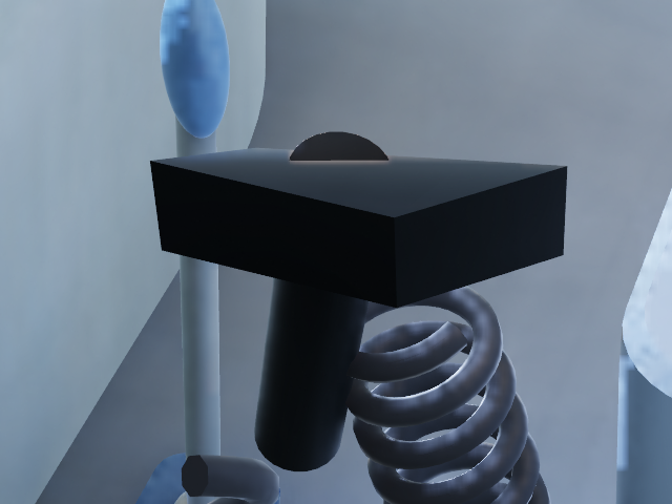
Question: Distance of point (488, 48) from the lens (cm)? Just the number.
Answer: 136.8

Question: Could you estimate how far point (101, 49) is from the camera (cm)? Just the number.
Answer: 103.4

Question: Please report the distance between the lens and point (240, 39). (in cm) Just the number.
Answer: 124.1

